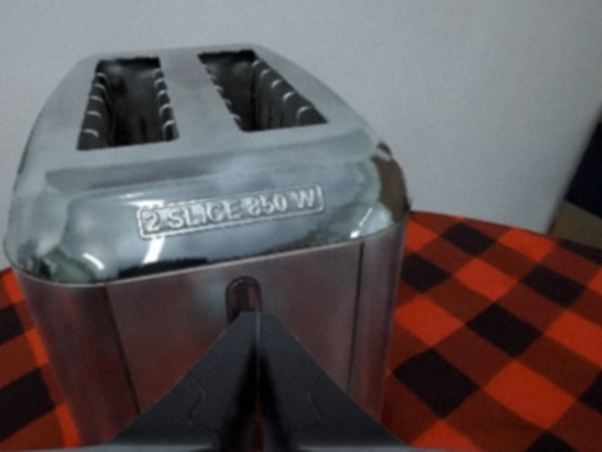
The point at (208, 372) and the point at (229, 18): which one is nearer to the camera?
the point at (208, 372)
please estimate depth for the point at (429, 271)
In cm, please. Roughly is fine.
39 cm
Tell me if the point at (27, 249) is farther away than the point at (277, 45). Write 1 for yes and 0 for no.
0
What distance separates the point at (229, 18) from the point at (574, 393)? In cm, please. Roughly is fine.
43 cm
